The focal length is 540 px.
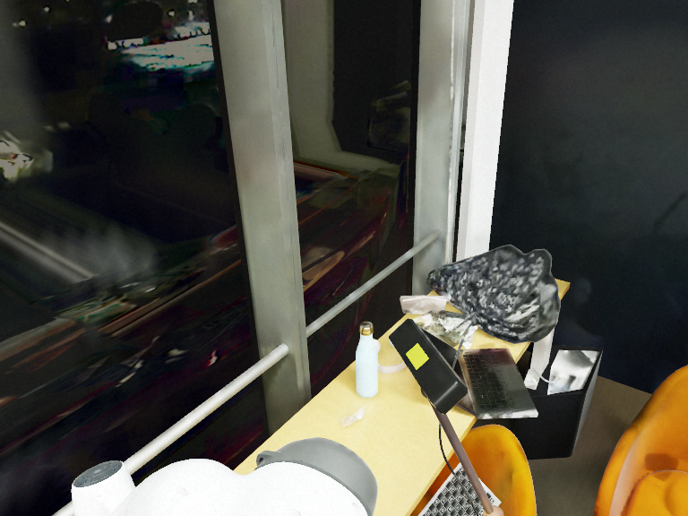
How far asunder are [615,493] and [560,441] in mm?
821

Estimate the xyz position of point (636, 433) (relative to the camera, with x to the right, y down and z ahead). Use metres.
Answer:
(0.901, 0.539, 1.677)

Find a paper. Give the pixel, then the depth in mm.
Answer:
[575, 377], 2304 mm

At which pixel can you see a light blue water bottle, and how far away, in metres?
(363,386), 1.704 metres

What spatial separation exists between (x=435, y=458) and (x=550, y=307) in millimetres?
842

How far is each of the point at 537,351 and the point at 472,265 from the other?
47.2 cm

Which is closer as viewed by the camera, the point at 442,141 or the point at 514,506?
the point at 514,506

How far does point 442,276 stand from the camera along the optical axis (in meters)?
2.232

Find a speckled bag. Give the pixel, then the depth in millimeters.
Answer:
[499,298], 1969 millimeters

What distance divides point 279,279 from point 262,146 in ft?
1.289

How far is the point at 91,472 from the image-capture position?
79.5 cm

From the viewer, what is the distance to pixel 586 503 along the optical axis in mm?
2200

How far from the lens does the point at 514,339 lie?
1.906 meters

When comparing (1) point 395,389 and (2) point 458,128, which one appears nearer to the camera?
(1) point 395,389

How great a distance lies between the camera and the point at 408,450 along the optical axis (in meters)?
1.535

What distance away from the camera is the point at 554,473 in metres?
2.333

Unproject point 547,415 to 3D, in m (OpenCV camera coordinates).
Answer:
(0.853, 0.658, 2.279)

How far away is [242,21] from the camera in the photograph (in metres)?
1.289

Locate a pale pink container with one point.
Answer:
(417, 306)

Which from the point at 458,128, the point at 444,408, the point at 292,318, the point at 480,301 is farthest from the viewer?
the point at 458,128

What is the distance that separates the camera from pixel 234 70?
4.488 feet
